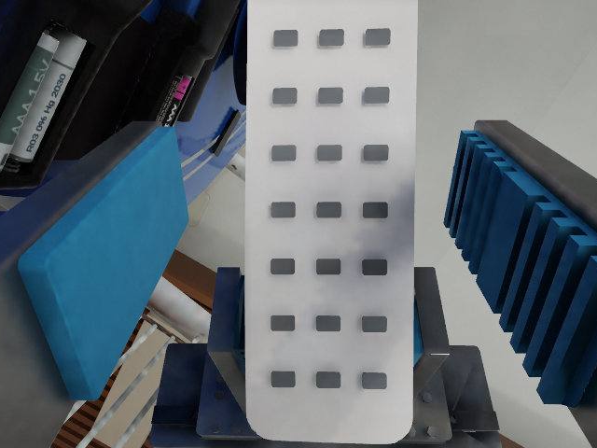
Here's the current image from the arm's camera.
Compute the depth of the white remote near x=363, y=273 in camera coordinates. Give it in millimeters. 93 mm
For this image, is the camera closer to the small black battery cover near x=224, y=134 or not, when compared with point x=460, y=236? nope
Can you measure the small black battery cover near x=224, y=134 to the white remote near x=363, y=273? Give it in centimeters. 32.0 cm
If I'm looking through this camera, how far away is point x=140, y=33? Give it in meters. 0.178 m
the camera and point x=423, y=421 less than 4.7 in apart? nope
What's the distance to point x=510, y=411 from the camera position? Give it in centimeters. 108.1 cm
